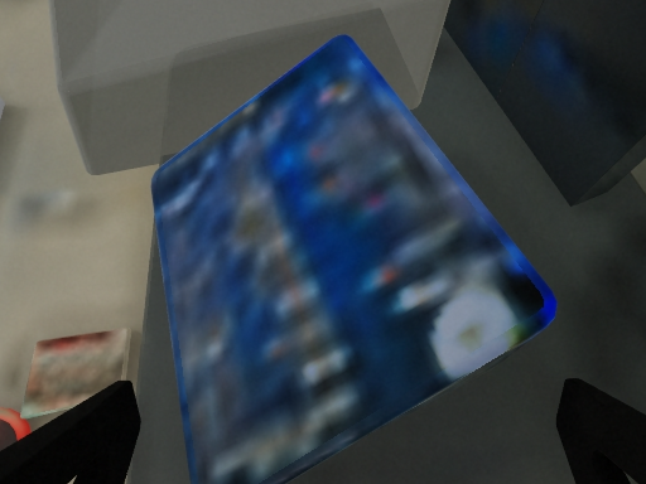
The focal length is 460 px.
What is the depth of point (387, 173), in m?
0.110
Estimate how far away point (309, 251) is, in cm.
11.1
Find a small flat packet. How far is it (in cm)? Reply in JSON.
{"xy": [76, 363], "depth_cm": 14.5}
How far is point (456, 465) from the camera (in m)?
0.128
